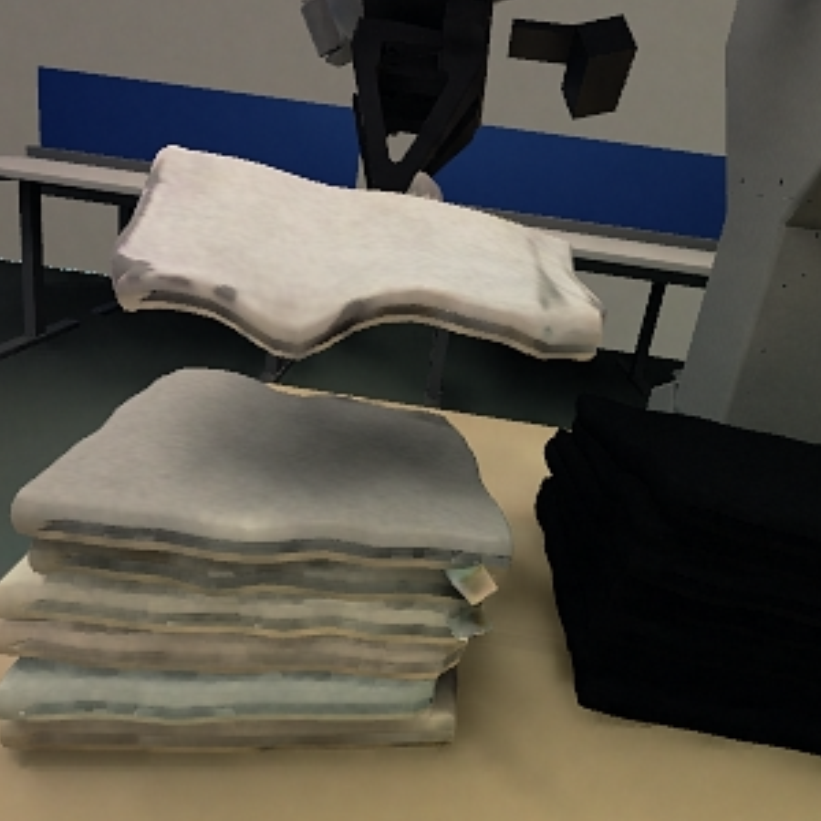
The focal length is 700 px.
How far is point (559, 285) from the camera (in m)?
0.241
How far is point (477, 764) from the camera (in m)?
0.247
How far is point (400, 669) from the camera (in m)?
0.237
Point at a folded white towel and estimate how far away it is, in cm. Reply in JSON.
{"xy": [485, 269], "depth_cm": 23.3}
